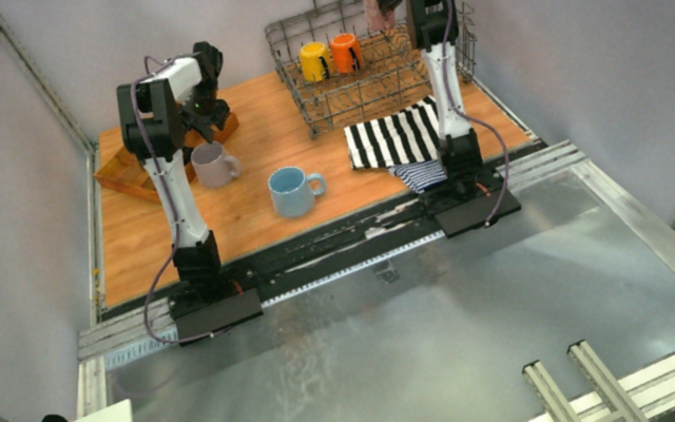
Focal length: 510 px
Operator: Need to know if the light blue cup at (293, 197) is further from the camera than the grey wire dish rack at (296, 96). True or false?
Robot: False
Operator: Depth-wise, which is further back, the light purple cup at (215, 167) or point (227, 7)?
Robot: Point (227, 7)
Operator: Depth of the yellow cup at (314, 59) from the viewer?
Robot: About 147.6 cm
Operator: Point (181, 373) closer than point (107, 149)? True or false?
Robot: True
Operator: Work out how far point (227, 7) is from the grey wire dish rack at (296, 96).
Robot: About 36.0 cm
